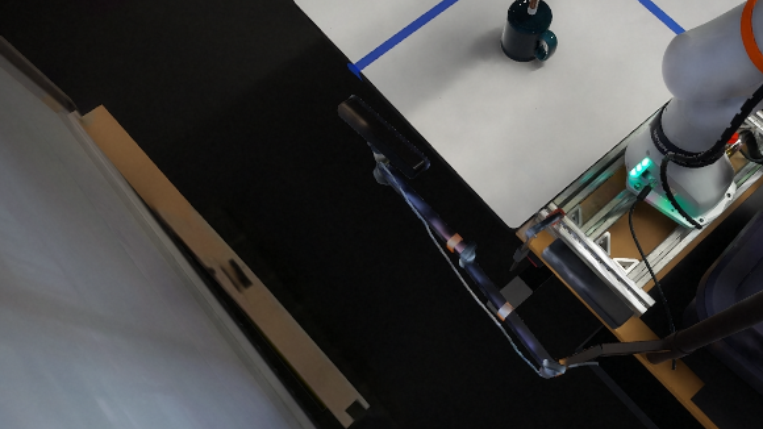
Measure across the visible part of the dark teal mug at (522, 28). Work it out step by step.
Physical size: about 9.6 cm
Endpoints: (504, 28), (549, 28)
Size in pixels = 549 - 504 = 45 px
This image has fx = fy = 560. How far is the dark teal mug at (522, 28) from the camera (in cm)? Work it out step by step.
Depth = focal length * physical size / size in pixels = 560 * 9.6 / 45 = 119.5 cm
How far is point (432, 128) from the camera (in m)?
1.207
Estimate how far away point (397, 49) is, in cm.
126.5
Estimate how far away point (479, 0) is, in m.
1.300
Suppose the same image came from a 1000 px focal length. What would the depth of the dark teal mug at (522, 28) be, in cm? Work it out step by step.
Depth = focal length * physical size / size in pixels = 1000 * 9.6 / 45 = 213.3 cm
